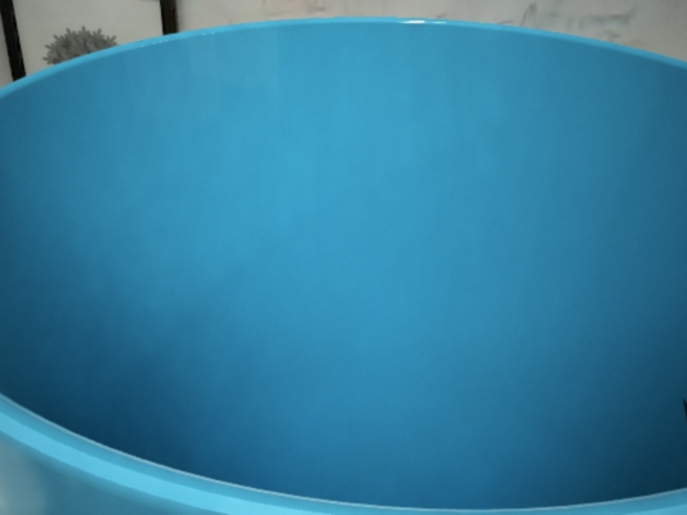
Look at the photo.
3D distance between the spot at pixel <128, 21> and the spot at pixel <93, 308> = 113.7 cm.
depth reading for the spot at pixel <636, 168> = 8.7 cm.
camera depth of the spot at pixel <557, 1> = 111.3 cm.
